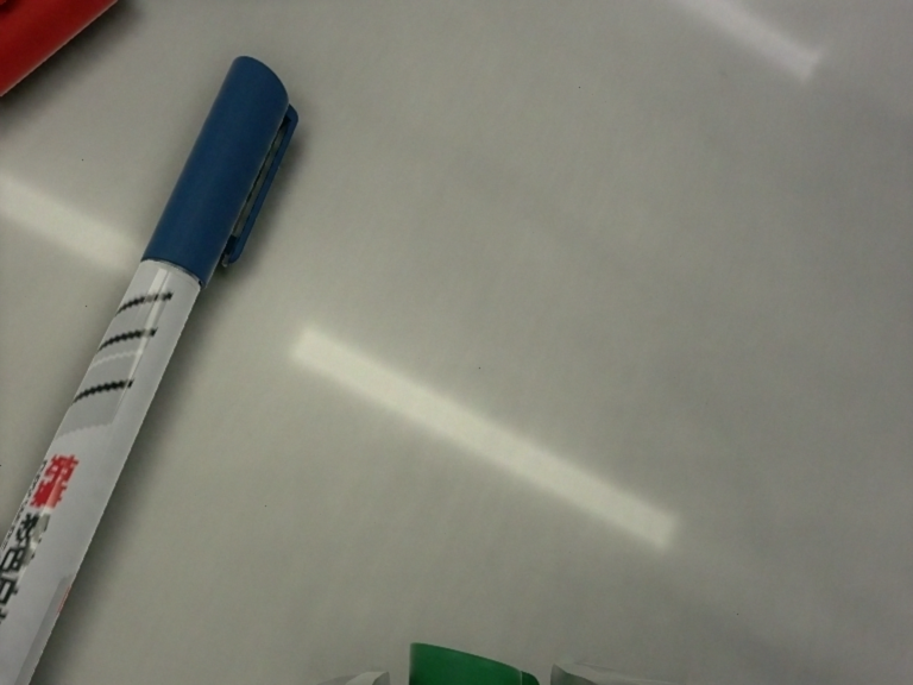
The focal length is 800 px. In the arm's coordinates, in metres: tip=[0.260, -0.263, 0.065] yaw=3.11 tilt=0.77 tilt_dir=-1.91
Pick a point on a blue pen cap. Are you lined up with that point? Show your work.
Blue pen cap: at (194, 233)
Where the gripper would land if it went straight down: (376, 628)
Offset right in the picture ≈ -0.034 m
Offset up in the picture ≈ 0.060 m
Picture right, in the arm's axes = (cos(yaw), sin(yaw)) = (cos(3.11), sin(3.11)) = (-1.000, 0.032)
Picture up, in the arm's axes = (-sin(yaw), cos(yaw)) = (-0.032, -1.000)
Move = offset right × picture right + offset up × picture up = -0.034 × (-1.000, 0.032) + 0.060 × (-0.032, -1.000) = (0.032, -0.061) m
Target = tip + move = (0.260, -0.263) + (0.032, -0.061) = (0.292, -0.324) m
Length of the move = √(0.032² + (-0.061)²) = 0.069 m
Lined up (within 0.02 m)? 0.069 ≥ 0.02, so no
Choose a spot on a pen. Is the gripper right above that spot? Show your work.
Pen: at (82, 440)
Where the gripper would land if it went straight down: (376, 628)
Offset right in the picture ≈ -0.046 m
Offset up in the picture ≈ 0.026 m
Picture right, in the arm's axes = (cos(yaw), sin(yaw)) = (cos(3.11), sin(3.11)) = (-1.000, 0.032)
Picture up, in the arm's axes = (-sin(yaw), cos(yaw)) = (-0.032, -1.000)
Move = offset right × picture right + offset up × picture up = -0.046 × (-1.000, 0.032) + 0.026 × (-0.032, -1.000) = (0.045, -0.027) m
Target = tip + move = (0.260, -0.263) + (0.045, -0.027) = (0.305, -0.290) m
Length of the move = √(0.045² + (-0.027)²) = 0.052 m
Lined up (within 0.02 m)? 0.052 ≥ 0.02, so no
